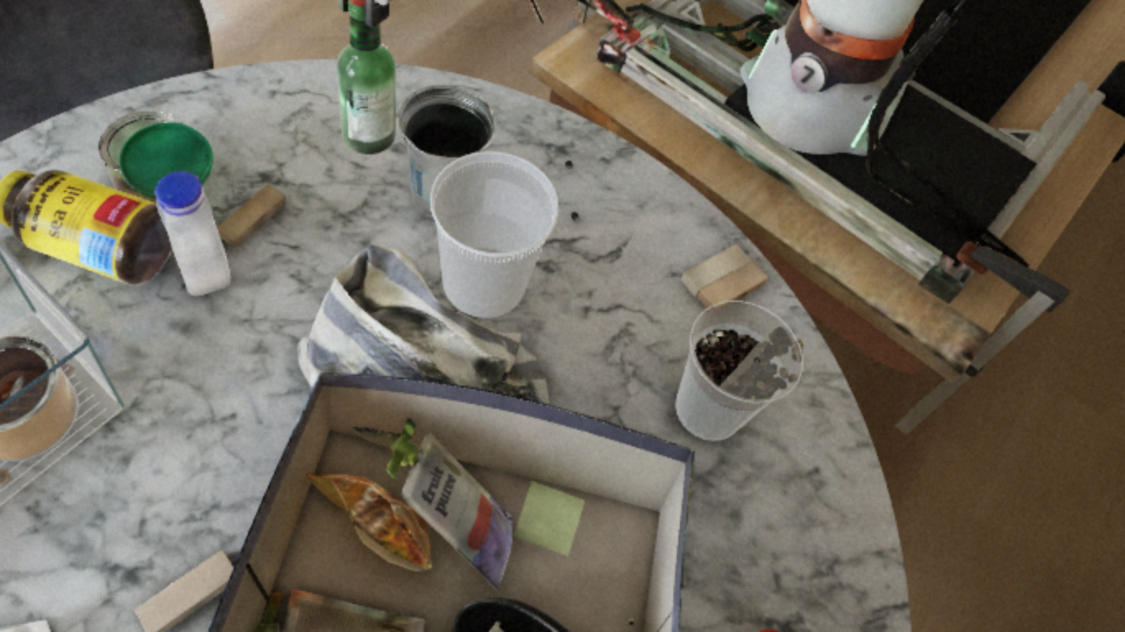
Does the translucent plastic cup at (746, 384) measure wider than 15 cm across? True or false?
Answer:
false
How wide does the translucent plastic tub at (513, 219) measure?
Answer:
Just about 10.8 cm.
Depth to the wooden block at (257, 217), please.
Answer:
Somewhere near 93.7 cm.
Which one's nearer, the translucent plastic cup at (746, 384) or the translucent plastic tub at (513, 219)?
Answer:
Pretty sure it's the translucent plastic cup.
